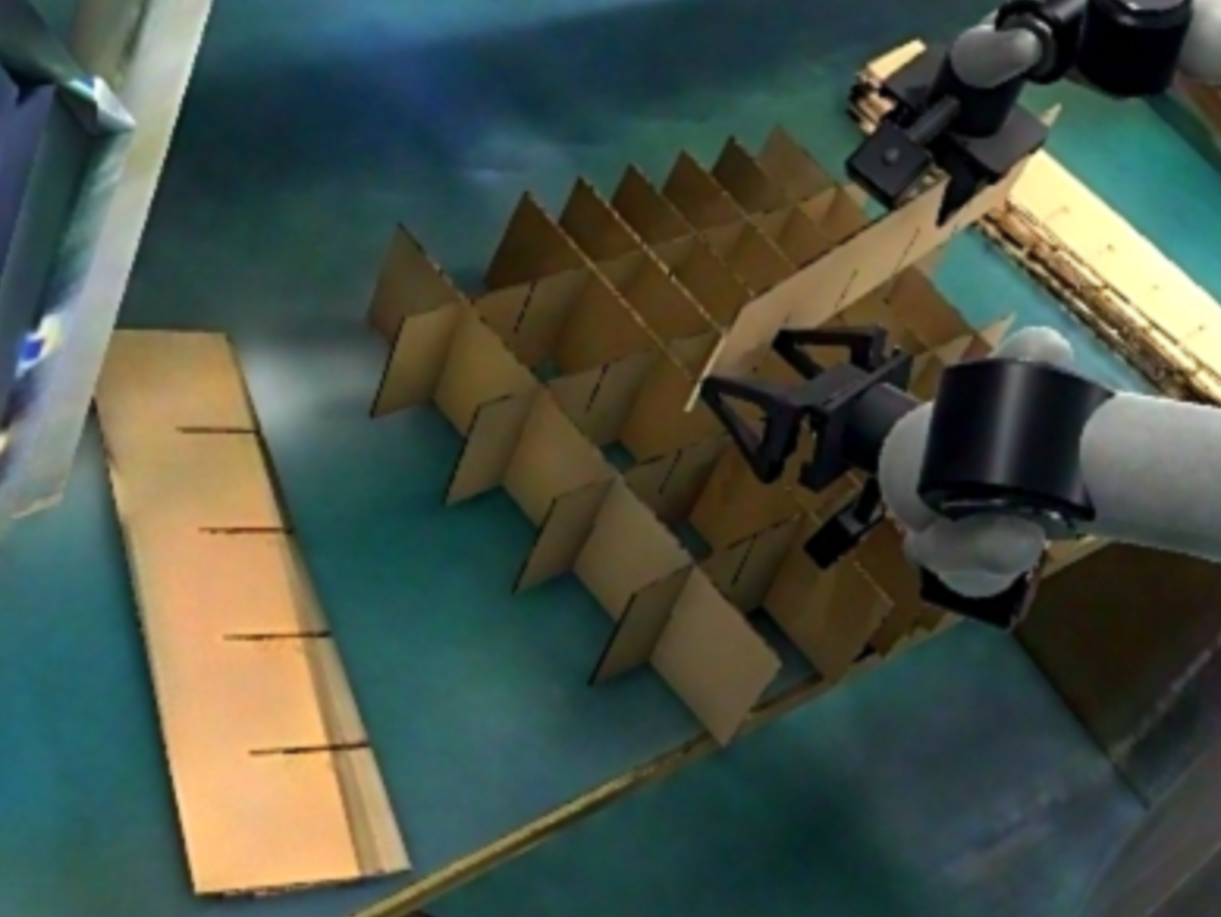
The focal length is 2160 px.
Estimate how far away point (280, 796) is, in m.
1.30
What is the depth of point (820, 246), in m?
1.75
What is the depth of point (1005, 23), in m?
1.33
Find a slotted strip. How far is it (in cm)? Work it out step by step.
Pixel: (221, 720)
Opposite edges: (141, 628), (288, 591)
Apparent size = √((288 - 141)² + (628 - 591)²) = 152 px
True size ≈ 9.9 cm
Distance = focal length × true size / apparent size = 2160 × 9.9 / 152 = 140.7 cm
